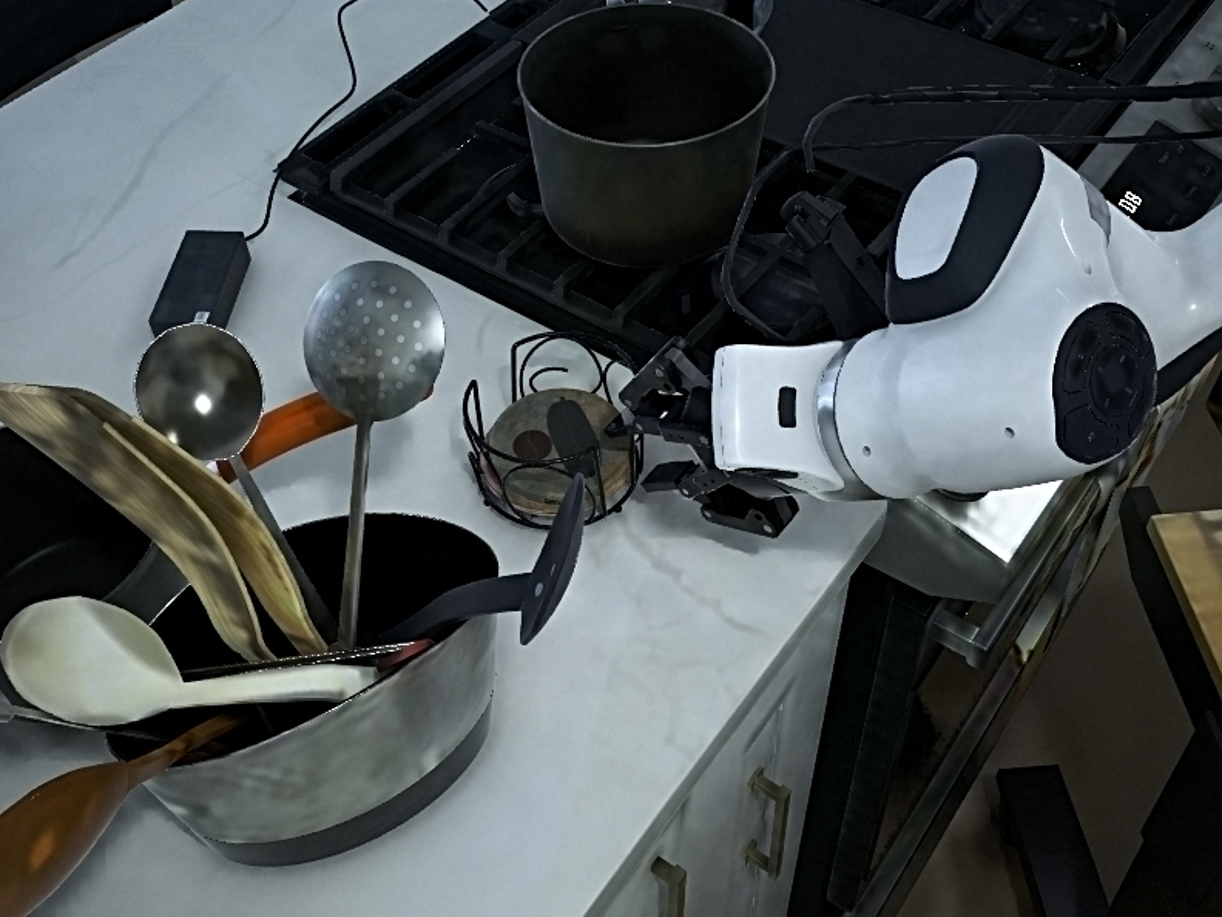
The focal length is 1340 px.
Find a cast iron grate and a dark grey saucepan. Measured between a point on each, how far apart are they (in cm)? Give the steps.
Cast iron grate: pixel (642, 337), depth ≈ 100.7 cm
Dark grey saucepan: pixel (670, 153), depth ≈ 93.9 cm
Difference across the image ≈ 12.6 cm
Depth difference = 100.7 − 93.9 = 6.8 cm
Distance = √(difference across the image² + depth difference²) = √(12.6² + 6.8²) = 14.3 cm
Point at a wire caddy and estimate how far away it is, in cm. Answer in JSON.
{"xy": [634, 459], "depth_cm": 90.7}
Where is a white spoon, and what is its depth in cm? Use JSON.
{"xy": [122, 676], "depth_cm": 67.6}
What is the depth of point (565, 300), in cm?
103.8
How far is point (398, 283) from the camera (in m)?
0.705
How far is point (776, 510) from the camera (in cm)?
81.2
